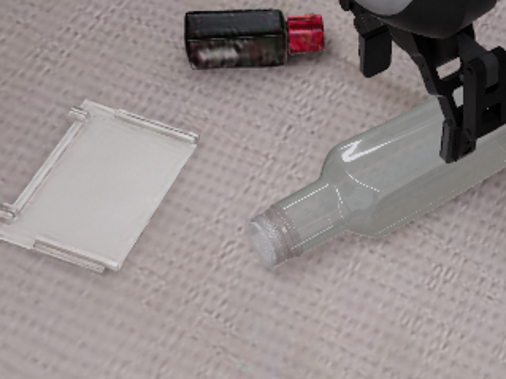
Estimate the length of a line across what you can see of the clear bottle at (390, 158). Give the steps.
Actual span: about 7.1 cm
Edges: (373, 127), (421, 215)
Span in pixels = sqrt((421 - 373)^2 + (215 - 127)^2) = 100 px
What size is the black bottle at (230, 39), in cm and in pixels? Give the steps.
Actual span: about 7.9 cm
Edges: (184, 42), (288, 36)
Span in pixels = sqrt((288 - 184)^2 + (42 - 36)^2) = 104 px
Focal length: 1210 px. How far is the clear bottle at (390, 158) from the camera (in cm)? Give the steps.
Distance = focal length * actual span / span in pixels = 1210 * 7.1 / 100 = 85.9 cm
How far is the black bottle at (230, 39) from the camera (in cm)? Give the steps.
Distance = focal length * actual span / span in pixels = 1210 * 7.9 / 104 = 91.9 cm
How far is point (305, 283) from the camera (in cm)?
82.4
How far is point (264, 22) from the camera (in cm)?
93.1
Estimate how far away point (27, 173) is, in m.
0.875
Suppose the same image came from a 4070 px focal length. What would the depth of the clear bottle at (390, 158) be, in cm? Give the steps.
Distance = focal length * actual span / span in pixels = 4070 * 7.1 / 100 = 289.0 cm
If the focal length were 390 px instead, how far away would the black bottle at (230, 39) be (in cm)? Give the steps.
Distance = focal length * actual span / span in pixels = 390 * 7.9 / 104 = 29.6 cm
